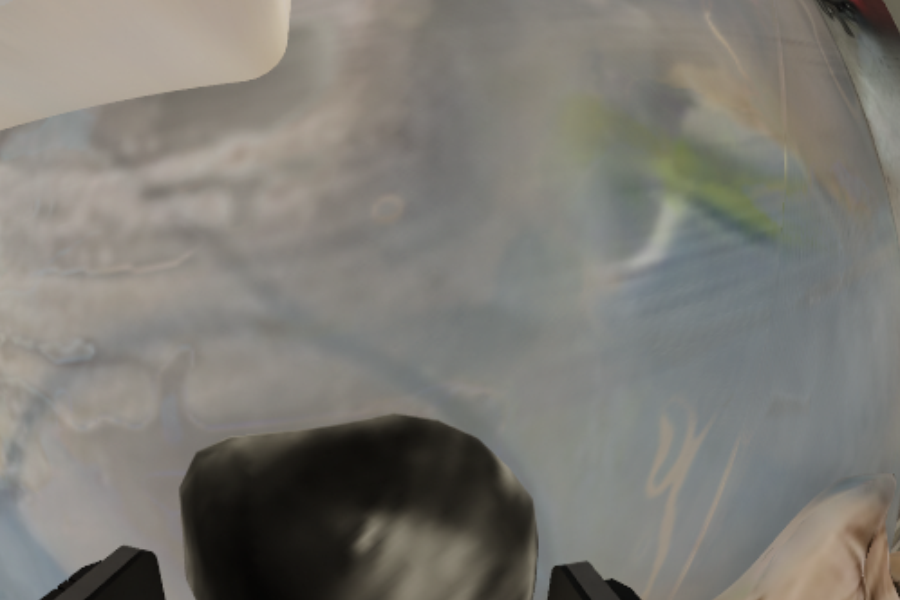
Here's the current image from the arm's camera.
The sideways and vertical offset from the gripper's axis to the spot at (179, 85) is 4 centimeters left and 12 centimeters up.
